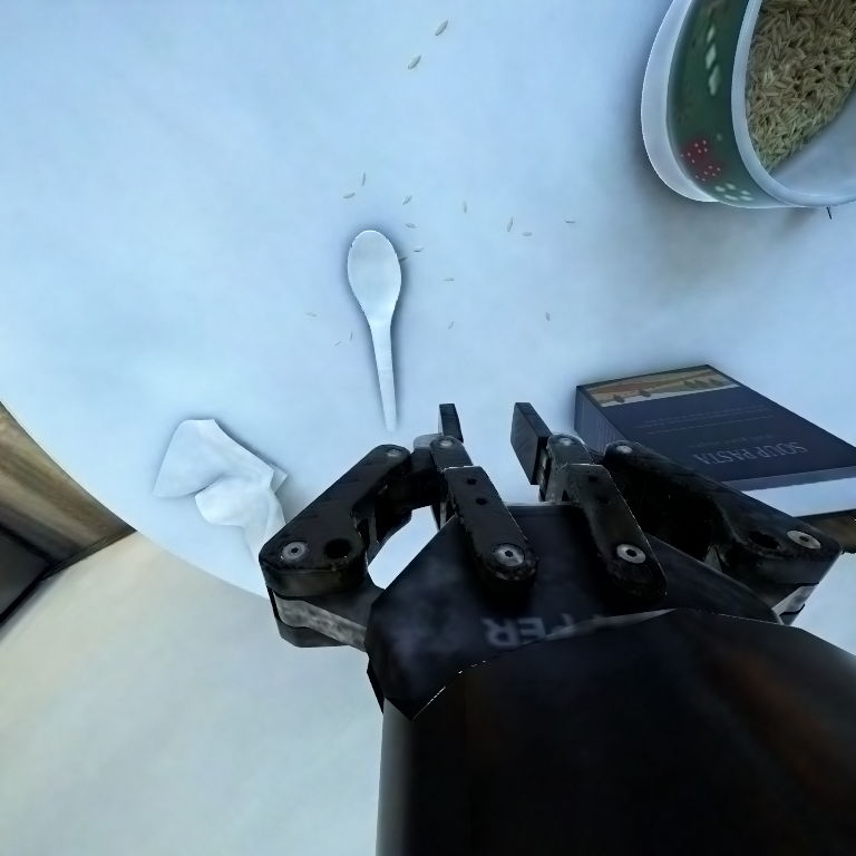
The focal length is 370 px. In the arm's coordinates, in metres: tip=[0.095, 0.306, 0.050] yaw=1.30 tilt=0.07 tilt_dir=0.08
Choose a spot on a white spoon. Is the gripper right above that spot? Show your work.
White spoon: pixel (379, 259)
Going straight down, the gripper lands at: (452, 344)
Gap right in the picture ≈ -0.051 m
Gap up in the picture ≈ 0.057 m
Picture right, in the arm's axes = (cos(yaw), sin(yaw)) = (cos(1.30), sin(1.30)) = (0.267, 0.964)
Picture up, in the arm's axes = (-sin(yaw), cos(yaw)) = (-0.964, 0.267)
Move = gap right × picture right + gap up × picture up = -0.051 × (0.267, 0.964) + 0.057 × (-0.964, 0.267) = (-0.069, -0.034) m
Target = tip + move = (0.095, 0.306) + (-0.069, -0.034) = (0.026, 0.272) m
Distance to move = √((-0.069)² + (-0.034)²) = 0.077 m
Lined up (within 0.02 m)? 0.077 ≥ 0.02, so no
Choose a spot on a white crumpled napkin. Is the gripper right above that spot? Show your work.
White crumpled napkin: pixel (215, 454)
Going straight down, the gripper lands at: (452, 344)
Gap right in the picture ≈ -0.194 m
Gap up in the picture ≈ -0.089 m
Picture right, in the arm's axes = (cos(yaw), sin(yaw)) = (cos(1.30), sin(1.30)) = (0.267, 0.964)
Picture up, in the arm's axes = (-sin(yaw), cos(yaw)) = (-0.964, 0.267)
Move = gap right × picture right + gap up × picture up = -0.194 × (0.267, 0.964) + (-0.089) × (-0.964, 0.267) = (0.034, -0.211) m
Target = tip + move = (0.095, 0.306) + (0.034, -0.211) = (0.129, 0.095) m
Distance to move = √(0.034² + (-0.211)²) = 0.214 m
Lined up (within 0.02 m)? 0.214 ≥ 0.02, so no
